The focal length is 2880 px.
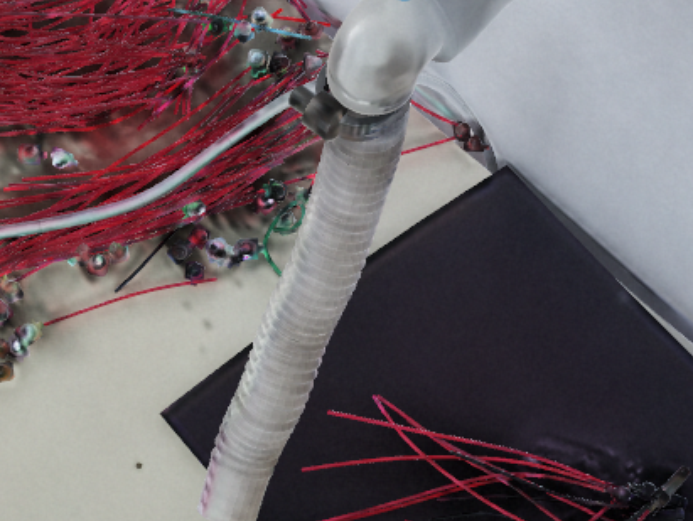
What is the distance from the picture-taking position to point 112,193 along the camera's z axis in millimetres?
973

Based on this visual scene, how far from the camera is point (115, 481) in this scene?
0.924 m

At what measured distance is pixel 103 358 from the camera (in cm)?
94.4

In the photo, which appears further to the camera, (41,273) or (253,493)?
(41,273)

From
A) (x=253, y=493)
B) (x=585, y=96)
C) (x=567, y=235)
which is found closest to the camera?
(x=253, y=493)

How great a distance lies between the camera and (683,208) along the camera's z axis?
906 millimetres

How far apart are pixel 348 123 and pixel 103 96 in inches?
10.94

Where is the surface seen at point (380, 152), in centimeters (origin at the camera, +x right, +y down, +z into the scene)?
(0.9, -2.7, 73.1)

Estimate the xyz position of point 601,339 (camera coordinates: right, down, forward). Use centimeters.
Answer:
(8.3, 2.6, 94.6)

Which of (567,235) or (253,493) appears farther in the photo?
(567,235)

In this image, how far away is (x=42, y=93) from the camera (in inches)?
38.78

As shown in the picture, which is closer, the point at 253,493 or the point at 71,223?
the point at 253,493

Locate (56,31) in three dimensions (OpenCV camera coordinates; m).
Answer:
(-0.101, -0.080, 0.999)

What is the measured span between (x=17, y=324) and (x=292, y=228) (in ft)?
0.318

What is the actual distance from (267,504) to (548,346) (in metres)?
0.107

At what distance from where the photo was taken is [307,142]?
97.7cm

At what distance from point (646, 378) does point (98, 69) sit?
218 millimetres

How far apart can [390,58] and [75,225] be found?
0.925 ft

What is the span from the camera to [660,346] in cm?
94.5

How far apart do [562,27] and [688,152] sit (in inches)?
2.14

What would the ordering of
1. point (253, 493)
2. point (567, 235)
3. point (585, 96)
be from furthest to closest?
point (567, 235) → point (585, 96) → point (253, 493)

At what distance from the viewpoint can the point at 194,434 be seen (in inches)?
36.60

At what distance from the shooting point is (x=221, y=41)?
100.1 centimetres
